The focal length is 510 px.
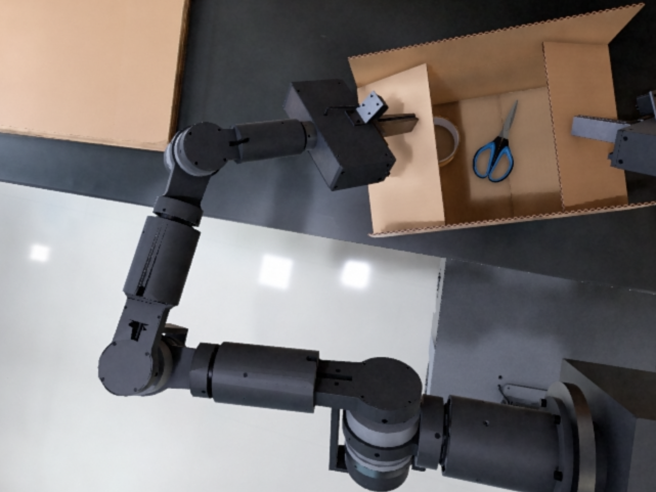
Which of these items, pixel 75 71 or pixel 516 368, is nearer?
pixel 75 71

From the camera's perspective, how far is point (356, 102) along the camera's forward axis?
694 mm

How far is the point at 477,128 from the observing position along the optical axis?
96.6cm

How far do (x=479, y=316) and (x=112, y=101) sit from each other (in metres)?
1.054

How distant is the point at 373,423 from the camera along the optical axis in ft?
1.974

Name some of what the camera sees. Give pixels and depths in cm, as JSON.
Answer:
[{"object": "flat cardboard blank", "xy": [142, 145], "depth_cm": 105.0}]

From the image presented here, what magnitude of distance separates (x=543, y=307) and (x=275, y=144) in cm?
103.8

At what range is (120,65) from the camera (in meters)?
1.033

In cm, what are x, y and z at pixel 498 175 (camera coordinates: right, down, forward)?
(31.2, -13.0, 96.2)

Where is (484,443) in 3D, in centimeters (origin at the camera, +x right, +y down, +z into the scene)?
(17.2, 21.9, 58.5)

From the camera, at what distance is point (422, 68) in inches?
28.84

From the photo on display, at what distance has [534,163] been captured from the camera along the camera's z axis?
0.948 m

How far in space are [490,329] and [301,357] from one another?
0.936 meters

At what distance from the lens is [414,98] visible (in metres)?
0.744

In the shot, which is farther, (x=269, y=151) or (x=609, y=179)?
(x=609, y=179)

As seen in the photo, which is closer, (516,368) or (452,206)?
(452,206)

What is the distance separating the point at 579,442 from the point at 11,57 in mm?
1236

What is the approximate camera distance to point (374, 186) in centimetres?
80.1
